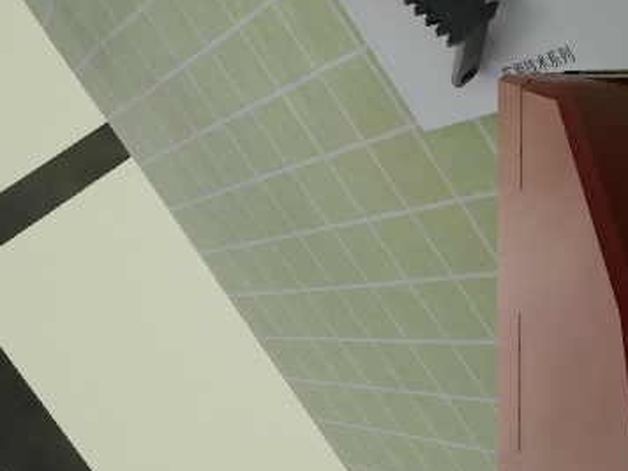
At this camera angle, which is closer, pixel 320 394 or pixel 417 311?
pixel 417 311

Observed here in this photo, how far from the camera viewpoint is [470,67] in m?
0.384

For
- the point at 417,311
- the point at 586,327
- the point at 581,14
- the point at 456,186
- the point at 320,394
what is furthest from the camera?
the point at 320,394

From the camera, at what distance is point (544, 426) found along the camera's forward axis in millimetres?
97

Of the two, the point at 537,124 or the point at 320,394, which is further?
the point at 320,394

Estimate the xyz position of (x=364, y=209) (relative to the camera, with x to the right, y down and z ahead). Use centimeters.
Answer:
(2.5, -1.3, 58.1)

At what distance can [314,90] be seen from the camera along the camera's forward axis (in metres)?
0.545

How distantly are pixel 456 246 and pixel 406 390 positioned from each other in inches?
7.26

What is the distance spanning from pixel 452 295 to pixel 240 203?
0.647ft

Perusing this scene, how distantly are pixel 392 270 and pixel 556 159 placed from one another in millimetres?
513

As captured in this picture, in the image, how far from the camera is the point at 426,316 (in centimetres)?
60.3

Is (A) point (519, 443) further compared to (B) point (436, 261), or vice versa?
(B) point (436, 261)

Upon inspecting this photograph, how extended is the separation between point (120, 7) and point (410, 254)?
237 millimetres

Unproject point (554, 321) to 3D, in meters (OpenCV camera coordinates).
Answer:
(0.019, 0.007, 0.090)

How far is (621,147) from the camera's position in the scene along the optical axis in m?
0.079

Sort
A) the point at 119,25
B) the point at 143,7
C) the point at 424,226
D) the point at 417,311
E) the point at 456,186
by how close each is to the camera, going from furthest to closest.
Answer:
the point at 119,25, the point at 143,7, the point at 417,311, the point at 424,226, the point at 456,186

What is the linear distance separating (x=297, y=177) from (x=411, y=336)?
0.353 feet

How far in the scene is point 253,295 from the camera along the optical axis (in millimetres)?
810

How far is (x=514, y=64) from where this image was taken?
14.80 inches

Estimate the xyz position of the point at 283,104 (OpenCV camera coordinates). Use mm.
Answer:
(-16, -66, 581)

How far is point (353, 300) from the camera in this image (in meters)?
0.668

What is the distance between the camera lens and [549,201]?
0.303 ft

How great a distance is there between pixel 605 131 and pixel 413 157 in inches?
16.91
